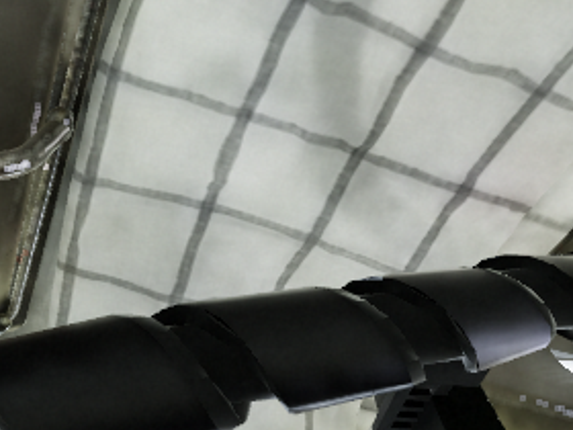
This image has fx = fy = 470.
- If I'm looking through this camera, how far away is the surface at (520, 17) (millimeters)? Leave out the unit.
= 127
- Which one is closer up, the surface at (363, 428) or the surface at (121, 154)?
= surface at (121, 154)
- Compare the surface at (533, 127) with the surface at (252, 283): which one is closer to the camera?
= surface at (533, 127)
- Looking at this photo, is the surface at (414, 377) farther from the camera than the surface at (123, 207)?
= no
- In three-dimensional space, how far apart are the surface at (121, 154) and the surface at (414, 377) (millimeters)? Leave out the unit.
= 112
